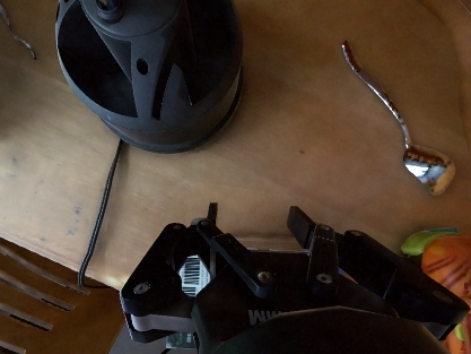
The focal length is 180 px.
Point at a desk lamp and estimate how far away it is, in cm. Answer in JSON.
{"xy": [139, 57], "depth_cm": 12.3}
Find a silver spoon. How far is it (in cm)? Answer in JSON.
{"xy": [418, 156], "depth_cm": 19.7}
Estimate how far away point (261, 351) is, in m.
0.039
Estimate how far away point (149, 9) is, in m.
0.117
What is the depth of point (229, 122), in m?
0.205
